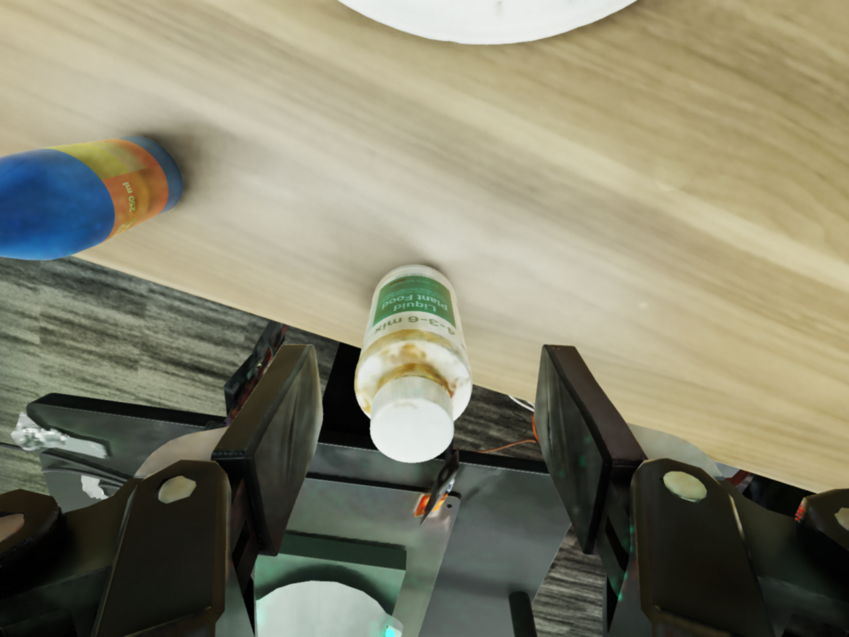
alignment offset from the tool axis to the blue bottle @ (105,204) ... Left 4 in and up 1 in.
remaining stroke from the fingertips to the blue bottle @ (105,204) ... 2 in.
the point at (669,400) left/right from fingers ... Right 5 in.
fingertip distance (the point at (795,186)) ... 8 in.
